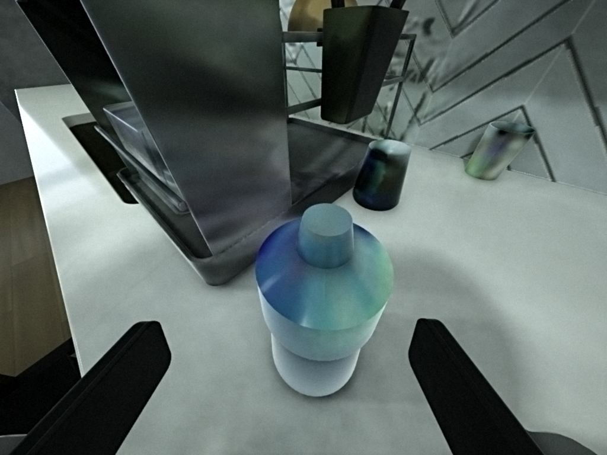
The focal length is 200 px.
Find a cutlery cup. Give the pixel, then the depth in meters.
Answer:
[370,37], 0.141 meters

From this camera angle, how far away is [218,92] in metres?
0.12

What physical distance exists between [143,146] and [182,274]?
140mm

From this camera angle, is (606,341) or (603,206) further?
(603,206)

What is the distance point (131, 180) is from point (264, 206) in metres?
0.26

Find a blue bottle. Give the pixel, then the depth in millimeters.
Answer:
(318, 288), 71 millimeters

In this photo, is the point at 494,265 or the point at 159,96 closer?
the point at 159,96

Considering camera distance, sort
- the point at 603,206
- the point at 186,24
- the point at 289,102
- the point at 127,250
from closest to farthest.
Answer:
the point at 186,24 → the point at 127,250 → the point at 603,206 → the point at 289,102

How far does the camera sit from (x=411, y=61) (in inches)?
16.17

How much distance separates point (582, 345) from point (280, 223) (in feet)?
0.98

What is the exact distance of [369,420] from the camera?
138mm

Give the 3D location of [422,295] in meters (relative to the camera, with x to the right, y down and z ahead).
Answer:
(0.124, 0.071, 0.205)

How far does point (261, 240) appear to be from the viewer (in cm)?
22.3

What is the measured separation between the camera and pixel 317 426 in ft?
0.45

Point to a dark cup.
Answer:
(392,156)

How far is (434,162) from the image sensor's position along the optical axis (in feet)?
1.39

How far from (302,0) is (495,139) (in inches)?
14.22

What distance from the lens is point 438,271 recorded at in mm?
226

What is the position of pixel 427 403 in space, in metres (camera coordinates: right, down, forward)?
(0.091, 0.129, 0.145)

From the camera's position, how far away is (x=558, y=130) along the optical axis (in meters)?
0.33
